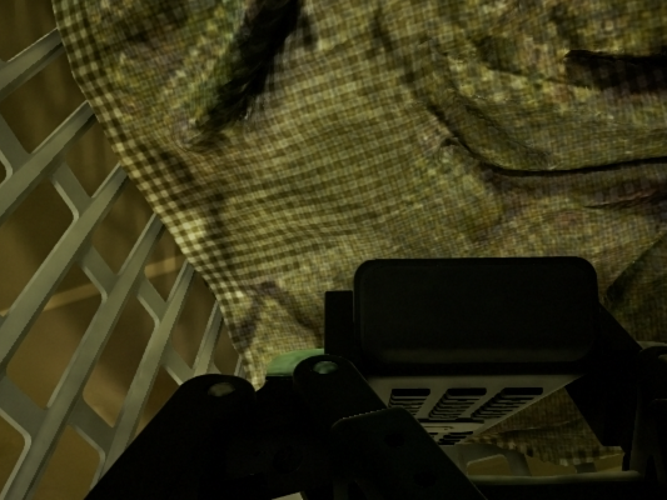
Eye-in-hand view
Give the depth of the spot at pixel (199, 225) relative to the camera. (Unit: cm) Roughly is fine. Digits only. 31
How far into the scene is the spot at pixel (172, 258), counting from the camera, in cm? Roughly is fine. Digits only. 40
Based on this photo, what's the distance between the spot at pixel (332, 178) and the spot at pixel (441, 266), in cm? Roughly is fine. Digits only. 15
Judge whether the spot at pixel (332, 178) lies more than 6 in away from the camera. Yes
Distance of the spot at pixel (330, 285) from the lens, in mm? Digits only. 313
